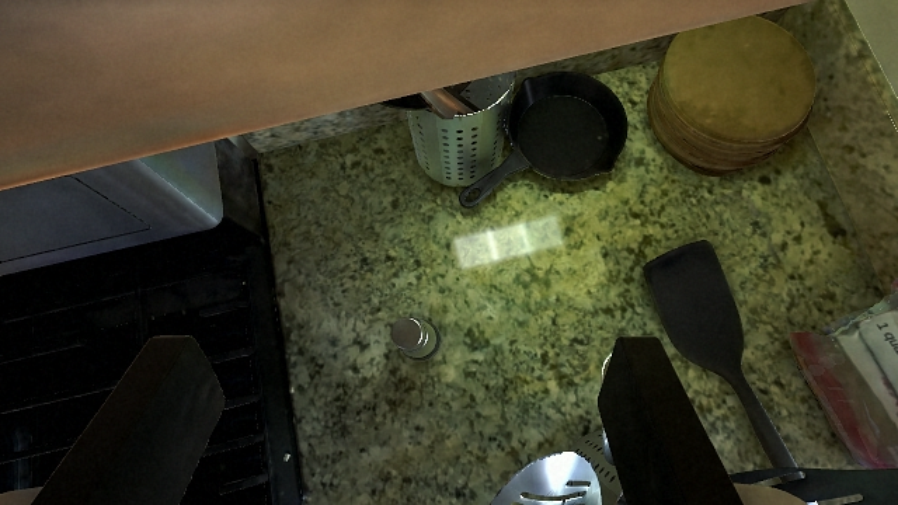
Input: Do you know how far the fingertips are from the pepper mill? I need it in metres. Number only.
Output: 0.327
Input: How far does the hand have to reach forward to get level with the slotted metal utensil at pixel <552, 476>? I need it in metres. Number only.
Output: 0.083
Input: how far in front of the tool tip is the point at <333, 18>, along the approach
I need it in metres. Number only.
Output: 0.013
